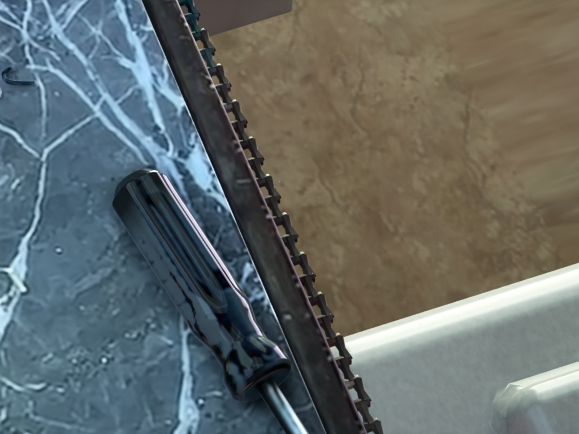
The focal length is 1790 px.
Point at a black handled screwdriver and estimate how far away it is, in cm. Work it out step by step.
Pixel: (165, 231)
Opposite edges: (187, 324), (241, 289)
Size in pixels = √((241 - 187)² + (324 - 289)²) = 64 px
Physical size ≈ 2.0 cm
Distance from the camera = focal length · physical size / size in pixels = 1790 · 2.0 / 64 = 55.9 cm
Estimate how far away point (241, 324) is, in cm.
54.1
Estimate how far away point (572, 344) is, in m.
1.344
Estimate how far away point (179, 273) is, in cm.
54.7
